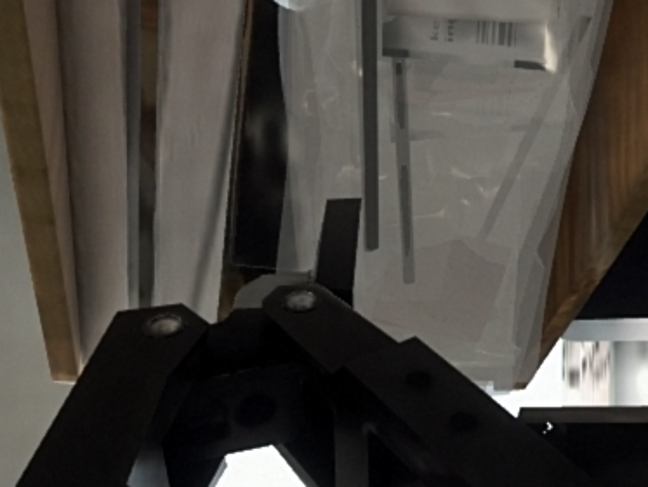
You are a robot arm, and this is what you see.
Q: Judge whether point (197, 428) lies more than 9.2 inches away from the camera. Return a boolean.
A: False
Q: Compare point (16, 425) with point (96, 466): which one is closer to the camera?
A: Point (96, 466).
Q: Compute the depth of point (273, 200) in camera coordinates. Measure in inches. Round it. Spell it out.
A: Eleven inches.
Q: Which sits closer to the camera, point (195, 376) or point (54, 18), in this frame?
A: Point (195, 376).
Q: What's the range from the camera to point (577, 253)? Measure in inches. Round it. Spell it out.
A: Ten inches.
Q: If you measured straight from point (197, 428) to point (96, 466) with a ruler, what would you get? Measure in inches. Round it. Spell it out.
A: One inch.
